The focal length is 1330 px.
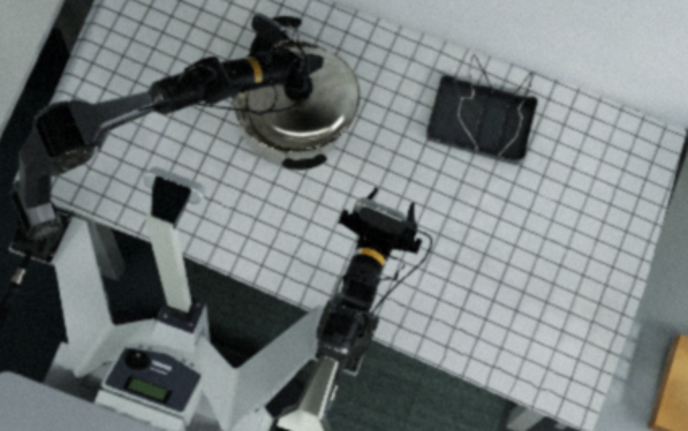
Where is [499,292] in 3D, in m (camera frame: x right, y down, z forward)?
(0.296, 0.146, 2.536)

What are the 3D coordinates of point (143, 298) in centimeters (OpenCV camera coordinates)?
(-48.6, 20.2, 325.7)

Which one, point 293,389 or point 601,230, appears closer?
point 601,230

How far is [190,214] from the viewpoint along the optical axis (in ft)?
8.362

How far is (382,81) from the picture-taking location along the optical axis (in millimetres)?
2651

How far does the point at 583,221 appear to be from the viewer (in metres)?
2.588

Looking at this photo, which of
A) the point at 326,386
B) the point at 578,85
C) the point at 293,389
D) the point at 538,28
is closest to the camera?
the point at 326,386

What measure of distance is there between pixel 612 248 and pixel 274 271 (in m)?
0.655

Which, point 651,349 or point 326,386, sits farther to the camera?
point 651,349

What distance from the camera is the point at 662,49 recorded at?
241.3 centimetres

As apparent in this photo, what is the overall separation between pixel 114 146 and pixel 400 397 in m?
1.038

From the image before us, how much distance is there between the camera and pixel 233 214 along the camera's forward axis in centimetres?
255.3

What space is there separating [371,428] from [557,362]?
0.806 m

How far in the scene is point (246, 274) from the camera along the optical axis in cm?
252.1

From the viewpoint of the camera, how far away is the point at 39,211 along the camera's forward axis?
7.655 ft

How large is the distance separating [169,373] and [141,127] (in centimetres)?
48.5

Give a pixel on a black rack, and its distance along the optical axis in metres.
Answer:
(457,101), 2.644 metres

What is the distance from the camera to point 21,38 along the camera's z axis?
8.654 ft
